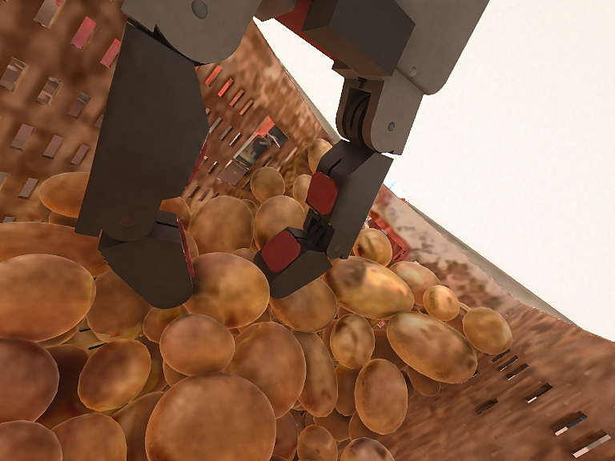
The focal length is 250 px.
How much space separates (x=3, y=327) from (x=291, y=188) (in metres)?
0.324

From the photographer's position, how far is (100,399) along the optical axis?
14.2cm

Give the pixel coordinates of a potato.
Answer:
[54,300]

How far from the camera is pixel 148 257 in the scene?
0.135 meters

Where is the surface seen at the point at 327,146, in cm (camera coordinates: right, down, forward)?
(2.8, -12.0, 35.9)

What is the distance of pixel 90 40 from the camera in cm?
15.1

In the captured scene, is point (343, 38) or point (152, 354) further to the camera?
point (152, 354)

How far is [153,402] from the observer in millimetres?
155

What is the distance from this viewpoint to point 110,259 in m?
0.126

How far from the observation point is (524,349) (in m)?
0.215

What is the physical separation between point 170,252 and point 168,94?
0.259 feet

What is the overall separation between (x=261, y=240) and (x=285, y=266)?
9.4 centimetres

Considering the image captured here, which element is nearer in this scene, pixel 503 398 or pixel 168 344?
pixel 168 344

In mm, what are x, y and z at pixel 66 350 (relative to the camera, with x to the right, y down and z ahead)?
(-154, 76, 160)

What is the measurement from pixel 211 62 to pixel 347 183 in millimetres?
103

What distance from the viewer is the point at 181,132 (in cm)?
11.2

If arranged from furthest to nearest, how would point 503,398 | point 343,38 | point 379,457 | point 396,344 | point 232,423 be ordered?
point 396,344
point 503,398
point 379,457
point 232,423
point 343,38

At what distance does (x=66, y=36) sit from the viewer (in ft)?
0.471
